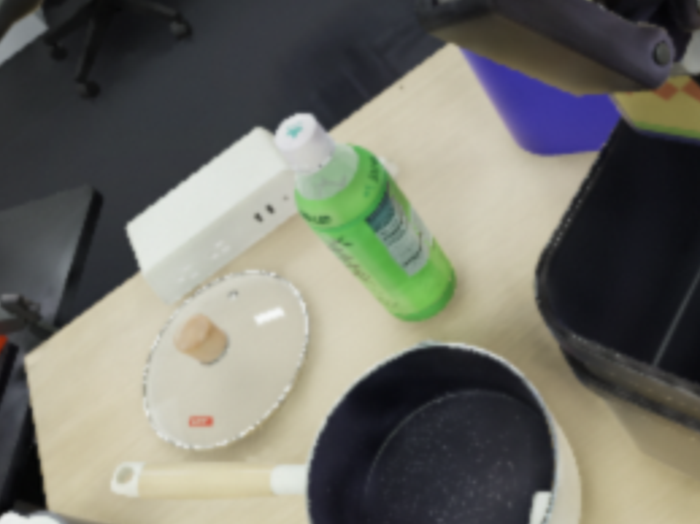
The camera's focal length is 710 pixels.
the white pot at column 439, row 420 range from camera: 52.1 cm.
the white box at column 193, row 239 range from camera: 67.6 cm.
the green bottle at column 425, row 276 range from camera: 53.4 cm.
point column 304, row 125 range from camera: 44.0 cm.
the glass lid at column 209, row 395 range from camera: 61.0 cm.
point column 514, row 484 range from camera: 47.1 cm.
